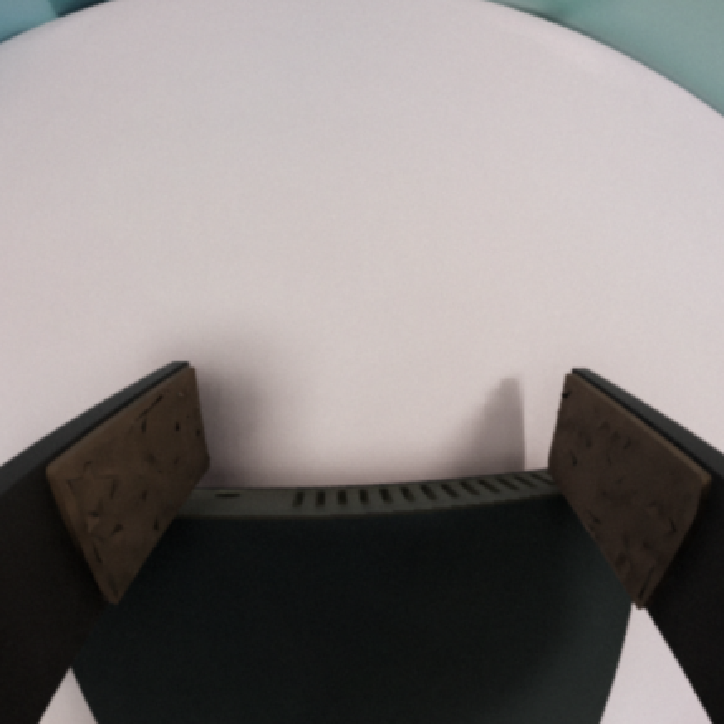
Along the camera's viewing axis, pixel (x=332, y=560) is 7.2 centimeters out.
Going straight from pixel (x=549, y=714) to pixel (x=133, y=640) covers 11.4 centimeters.
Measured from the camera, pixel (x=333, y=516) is 7.3 centimeters away.
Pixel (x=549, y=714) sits 6.9 centimeters from the camera.
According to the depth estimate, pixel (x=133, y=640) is 6.6 centimeters from the camera.
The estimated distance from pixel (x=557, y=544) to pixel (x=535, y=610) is 1.8 centimeters.
